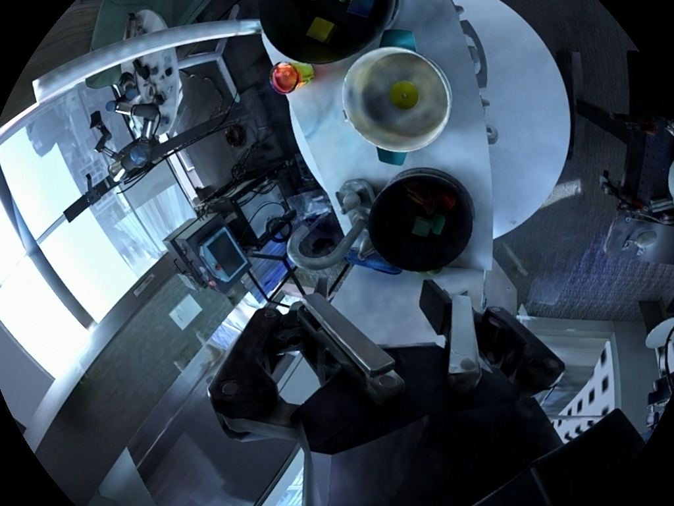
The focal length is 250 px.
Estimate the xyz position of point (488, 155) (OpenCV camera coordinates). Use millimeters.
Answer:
(212, -136, 288)

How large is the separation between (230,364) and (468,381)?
0.259ft

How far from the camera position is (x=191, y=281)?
1614 mm

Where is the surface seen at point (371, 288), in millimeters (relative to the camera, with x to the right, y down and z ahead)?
(68, 71, 488)

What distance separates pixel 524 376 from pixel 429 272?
382mm

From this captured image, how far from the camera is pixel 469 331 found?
0.085 metres

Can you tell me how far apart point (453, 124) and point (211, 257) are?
143.8cm

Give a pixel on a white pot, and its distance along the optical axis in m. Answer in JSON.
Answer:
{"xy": [361, 82], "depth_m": 0.269}

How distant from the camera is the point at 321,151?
42.1cm

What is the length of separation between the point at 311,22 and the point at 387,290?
467mm

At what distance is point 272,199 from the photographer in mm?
1900

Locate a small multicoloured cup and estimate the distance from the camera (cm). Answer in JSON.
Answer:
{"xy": [287, 80], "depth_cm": 32.3}

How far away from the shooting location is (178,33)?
0.162m

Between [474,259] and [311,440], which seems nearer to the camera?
[311,440]

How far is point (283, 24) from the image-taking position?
23.0cm

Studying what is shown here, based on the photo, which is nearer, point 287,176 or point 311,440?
point 311,440

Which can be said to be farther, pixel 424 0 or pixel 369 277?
pixel 369 277

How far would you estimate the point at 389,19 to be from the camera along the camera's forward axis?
0.567ft

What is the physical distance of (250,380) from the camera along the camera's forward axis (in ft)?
0.231
